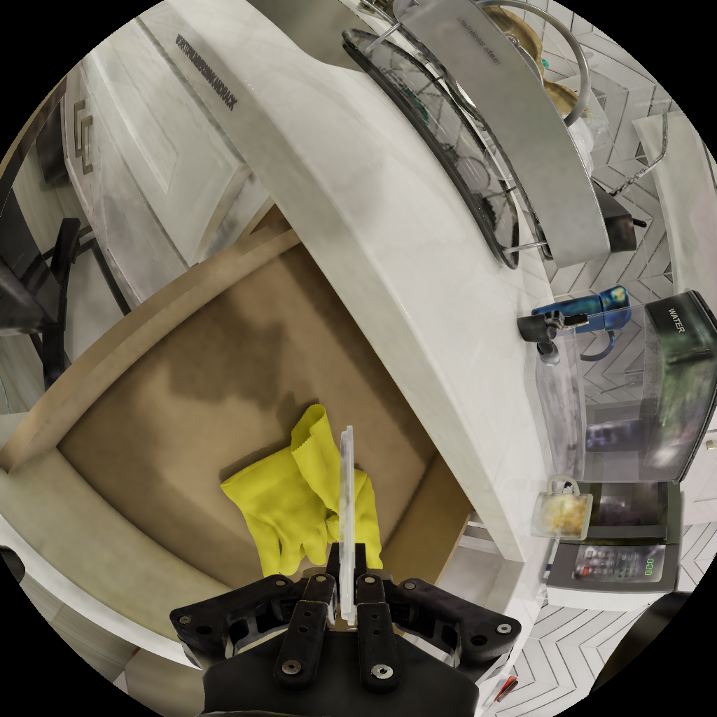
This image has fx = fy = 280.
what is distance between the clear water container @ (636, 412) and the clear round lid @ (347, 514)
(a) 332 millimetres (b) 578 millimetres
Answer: a
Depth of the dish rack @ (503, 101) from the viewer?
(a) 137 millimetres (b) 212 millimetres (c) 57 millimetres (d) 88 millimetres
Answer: a
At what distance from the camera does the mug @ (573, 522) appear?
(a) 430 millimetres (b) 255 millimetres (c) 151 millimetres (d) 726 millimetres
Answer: b
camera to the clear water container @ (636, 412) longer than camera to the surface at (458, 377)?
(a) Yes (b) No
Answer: a
